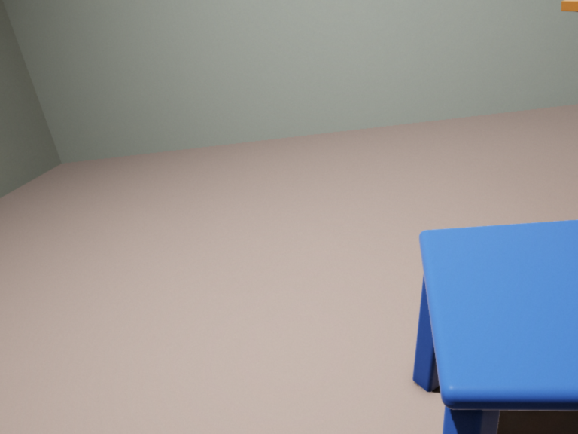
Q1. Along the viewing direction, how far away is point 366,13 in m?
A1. 2.00

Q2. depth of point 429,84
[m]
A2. 2.08

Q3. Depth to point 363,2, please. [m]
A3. 1.99

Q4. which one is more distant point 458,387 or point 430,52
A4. point 430,52

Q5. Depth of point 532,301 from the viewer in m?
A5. 0.49

